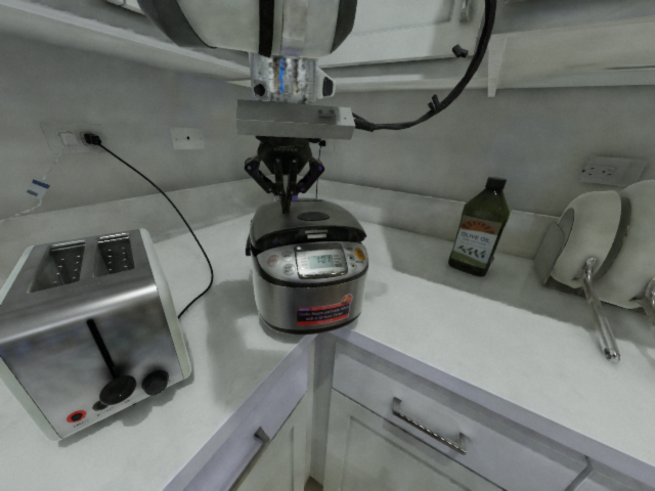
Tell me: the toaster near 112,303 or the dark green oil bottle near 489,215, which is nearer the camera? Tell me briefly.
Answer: Going with the toaster.
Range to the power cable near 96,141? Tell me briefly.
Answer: Roughly 609 mm.
